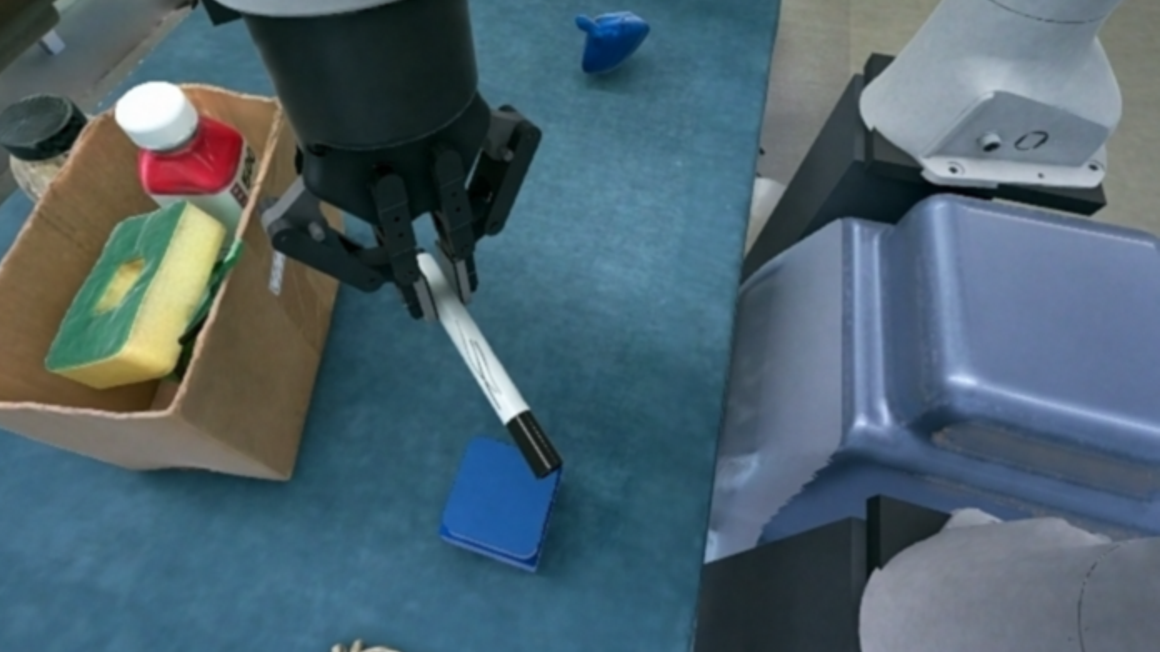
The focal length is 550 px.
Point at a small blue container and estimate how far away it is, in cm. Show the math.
Pixel: (610, 47)
Edges: (583, 44), (643, 40)
Size in pixels = √((643 - 583)² + (44 - 40)²) = 60 px
True size ≈ 6.7 cm
Depth = focal length × true size / size in pixels = 550 × 6.7 / 60 = 61.4 cm
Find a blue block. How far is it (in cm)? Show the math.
Pixel: (499, 521)
Edges: (453, 484), (549, 518)
Size in pixels = √((549 - 453)² + (518 - 484)²) = 102 px
True size ≈ 6.6 cm
Depth = focal length × true size / size in pixels = 550 × 6.6 / 102 = 35.6 cm
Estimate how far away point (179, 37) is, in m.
0.674
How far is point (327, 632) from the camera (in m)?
0.357
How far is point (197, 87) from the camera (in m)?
0.388
